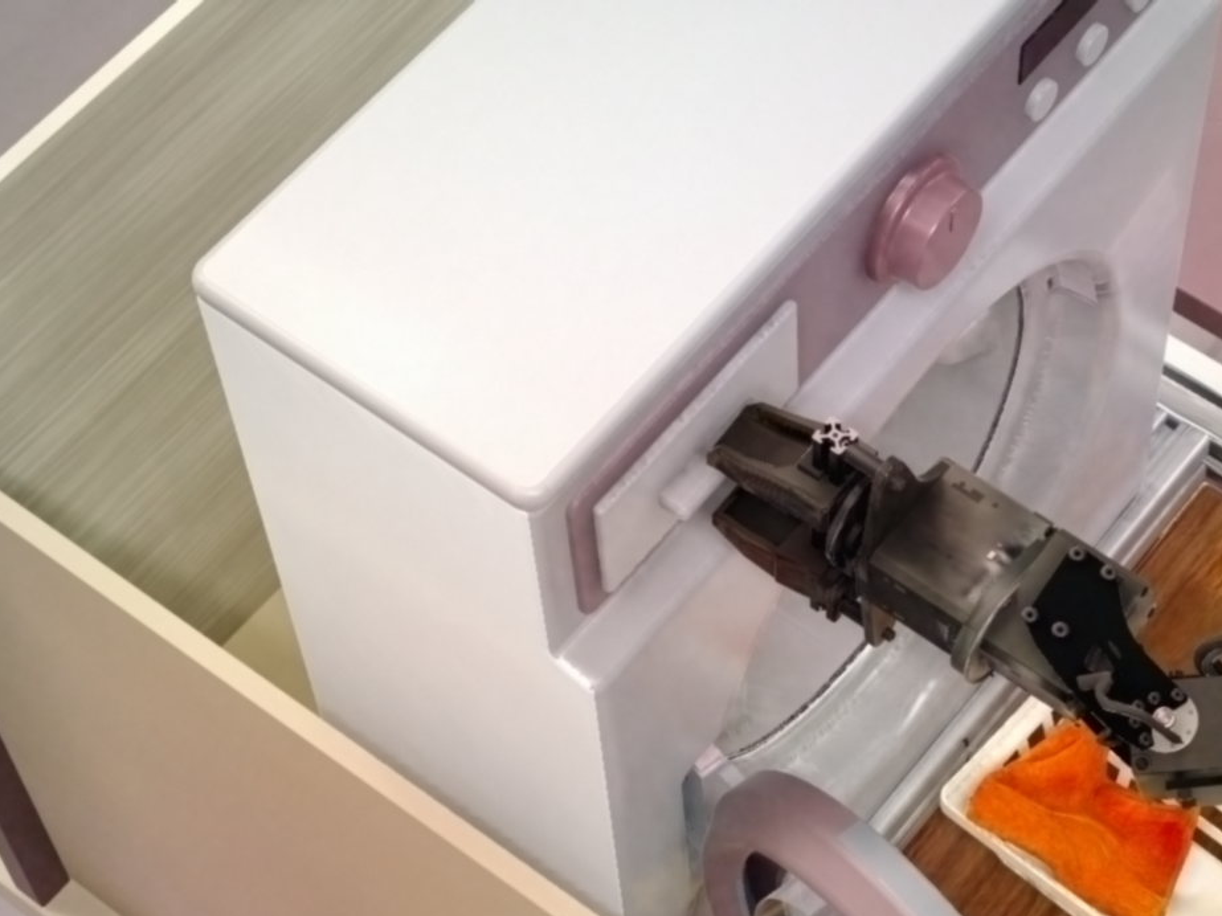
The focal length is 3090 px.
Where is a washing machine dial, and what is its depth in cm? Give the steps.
Location: (912, 249)
Endpoints: (889, 285), (961, 167)
Size in pixels = sqrt((961 - 889)^2 + (285 - 167)^2) = 138 px
Actual size: about 4.7 cm
Depth = focal length * actual size / size in pixels = 3090 * 4.7 / 138 = 105.2 cm
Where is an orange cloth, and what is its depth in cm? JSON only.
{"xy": [1049, 805], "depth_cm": 135.8}
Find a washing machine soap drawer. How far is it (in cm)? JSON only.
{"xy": [674, 475], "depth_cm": 97.9}
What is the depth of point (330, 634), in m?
1.122
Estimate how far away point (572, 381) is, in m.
0.938
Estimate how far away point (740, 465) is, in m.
0.955
